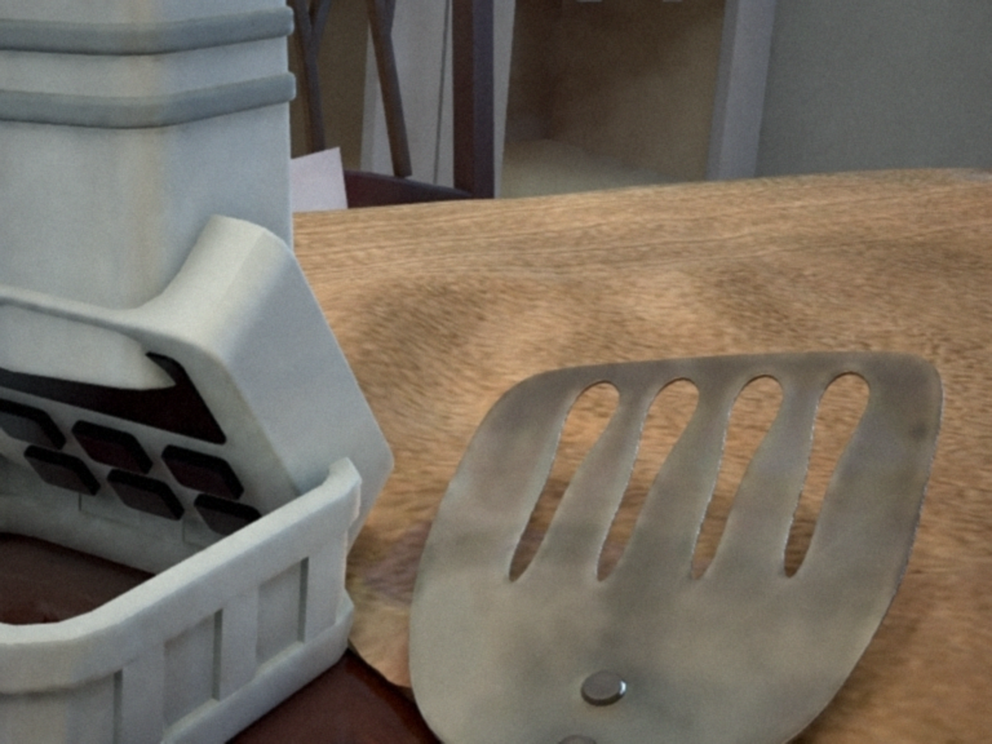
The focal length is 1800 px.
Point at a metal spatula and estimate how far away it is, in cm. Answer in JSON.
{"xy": [509, 677], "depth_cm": 23.7}
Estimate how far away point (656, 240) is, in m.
0.494
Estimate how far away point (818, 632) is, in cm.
23.4
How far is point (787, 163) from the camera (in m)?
2.175
